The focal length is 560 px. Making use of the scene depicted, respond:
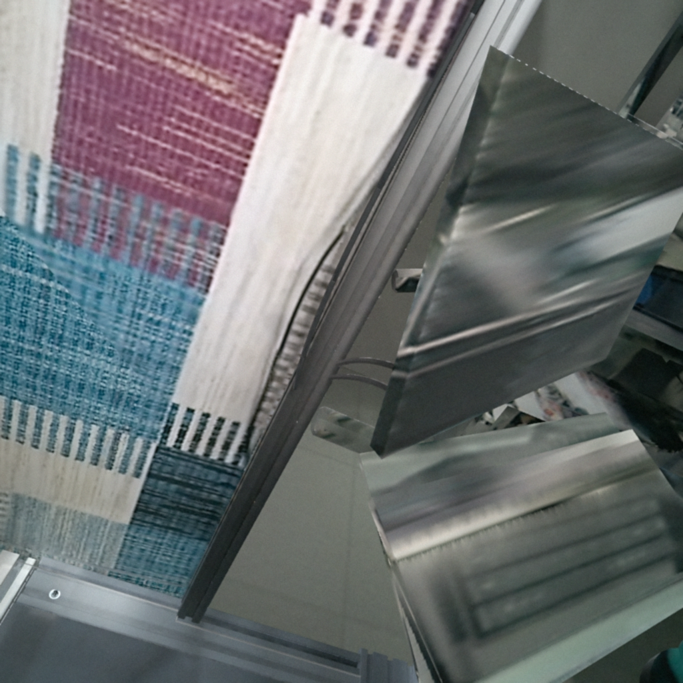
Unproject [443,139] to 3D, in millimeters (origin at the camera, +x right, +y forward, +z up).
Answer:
(67, 367, 132)

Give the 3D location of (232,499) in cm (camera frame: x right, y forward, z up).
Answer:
(-11.5, 59.2, -16.7)

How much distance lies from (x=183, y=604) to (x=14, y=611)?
18.1 centimetres

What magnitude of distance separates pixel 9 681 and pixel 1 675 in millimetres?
10

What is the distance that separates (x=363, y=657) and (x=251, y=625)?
0.518 ft

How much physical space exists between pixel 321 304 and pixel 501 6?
21.9 cm

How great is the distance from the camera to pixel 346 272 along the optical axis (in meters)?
0.425

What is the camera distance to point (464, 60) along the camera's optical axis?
332 millimetres

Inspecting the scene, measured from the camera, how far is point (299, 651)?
2.359ft

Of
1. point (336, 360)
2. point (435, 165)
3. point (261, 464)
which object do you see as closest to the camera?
point (435, 165)

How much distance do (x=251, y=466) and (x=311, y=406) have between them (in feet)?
0.323

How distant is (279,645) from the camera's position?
714 mm

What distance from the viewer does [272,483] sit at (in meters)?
0.545

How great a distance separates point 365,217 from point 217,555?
42.4cm

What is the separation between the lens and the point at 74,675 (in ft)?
1.955

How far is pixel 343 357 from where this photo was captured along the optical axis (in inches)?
17.99

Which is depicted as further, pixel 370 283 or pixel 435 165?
pixel 370 283

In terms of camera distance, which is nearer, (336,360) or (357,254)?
(357,254)

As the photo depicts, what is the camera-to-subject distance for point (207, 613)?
2.322 ft

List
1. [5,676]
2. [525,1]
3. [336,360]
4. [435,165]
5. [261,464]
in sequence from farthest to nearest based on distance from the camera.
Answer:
[5,676] → [261,464] → [336,360] → [435,165] → [525,1]

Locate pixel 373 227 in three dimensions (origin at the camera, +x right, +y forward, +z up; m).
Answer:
(0.022, 0.394, 0.080)

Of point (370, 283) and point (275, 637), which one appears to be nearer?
point (370, 283)

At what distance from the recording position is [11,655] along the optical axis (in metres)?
0.586
